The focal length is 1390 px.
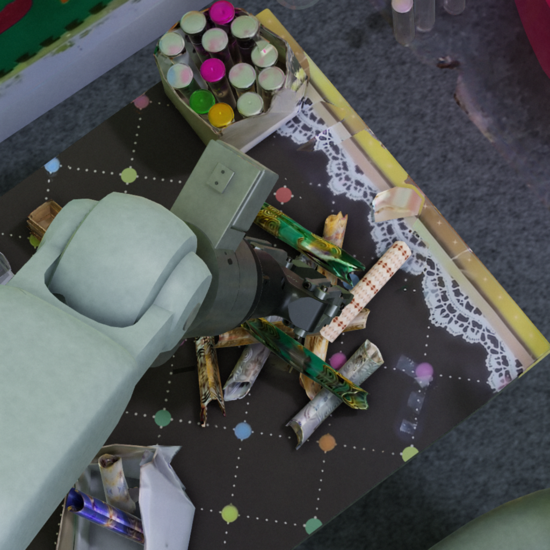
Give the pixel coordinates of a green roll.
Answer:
(304, 237)

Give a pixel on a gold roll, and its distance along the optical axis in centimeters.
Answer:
(203, 358), 114.6 centimeters

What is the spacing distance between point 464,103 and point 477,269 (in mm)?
357

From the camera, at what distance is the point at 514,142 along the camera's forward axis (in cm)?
145.2

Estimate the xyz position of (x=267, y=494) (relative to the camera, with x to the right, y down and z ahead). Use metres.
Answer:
(-0.006, 0.177, 1.126)

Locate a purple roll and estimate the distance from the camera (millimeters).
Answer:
[128,522], 1086 millimeters

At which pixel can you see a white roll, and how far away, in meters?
[239,381], 1.138 meters

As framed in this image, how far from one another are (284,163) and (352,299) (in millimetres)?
169

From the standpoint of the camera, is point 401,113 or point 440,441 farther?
point 401,113

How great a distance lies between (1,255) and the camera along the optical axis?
1.109 meters

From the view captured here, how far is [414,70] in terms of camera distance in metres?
1.486

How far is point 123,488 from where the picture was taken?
1087 mm

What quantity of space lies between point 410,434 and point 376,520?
0.842ft

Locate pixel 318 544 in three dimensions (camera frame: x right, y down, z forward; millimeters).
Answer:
(43, 263, 1359)

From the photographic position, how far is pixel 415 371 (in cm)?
114.2

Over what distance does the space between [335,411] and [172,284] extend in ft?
1.235

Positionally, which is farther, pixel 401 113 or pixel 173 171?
pixel 401 113

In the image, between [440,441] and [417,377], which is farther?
[440,441]

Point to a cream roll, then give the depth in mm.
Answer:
(335, 327), 1097 mm

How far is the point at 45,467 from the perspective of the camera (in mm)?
680

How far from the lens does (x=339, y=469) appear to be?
1126 mm

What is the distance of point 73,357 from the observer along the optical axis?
72.6 centimetres
